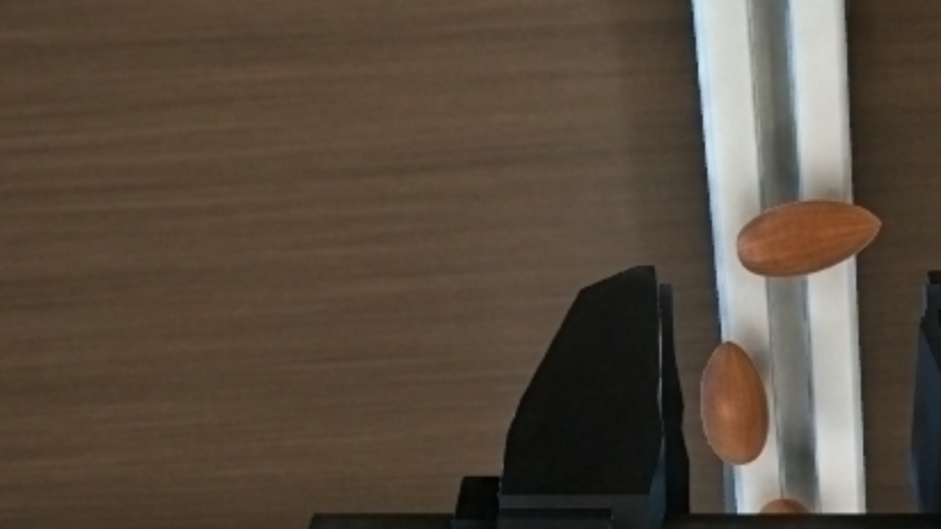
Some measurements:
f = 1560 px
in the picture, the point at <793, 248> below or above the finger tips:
Above.
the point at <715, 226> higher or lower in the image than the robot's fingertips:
Higher.
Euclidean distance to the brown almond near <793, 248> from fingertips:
24 millimetres.
